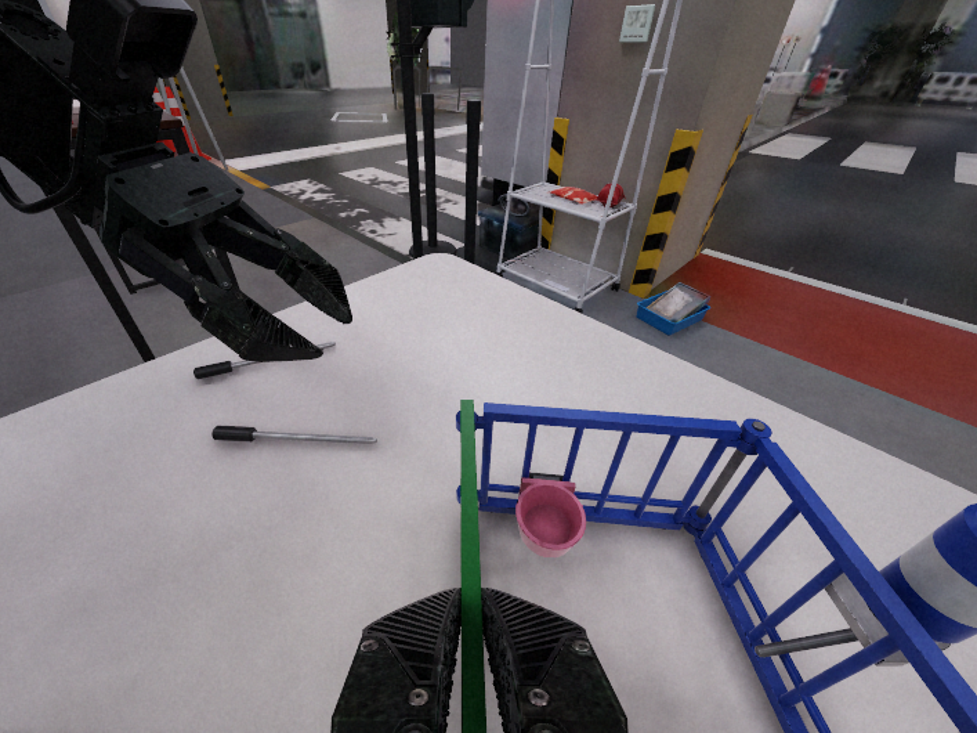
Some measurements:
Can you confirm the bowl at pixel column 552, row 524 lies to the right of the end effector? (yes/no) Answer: yes
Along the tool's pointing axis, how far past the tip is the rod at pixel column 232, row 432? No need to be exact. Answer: about 18 cm
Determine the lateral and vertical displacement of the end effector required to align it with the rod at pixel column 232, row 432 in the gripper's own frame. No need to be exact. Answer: 20 cm to the left and 5 cm up
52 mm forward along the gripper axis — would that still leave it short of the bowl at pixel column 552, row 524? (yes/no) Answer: yes
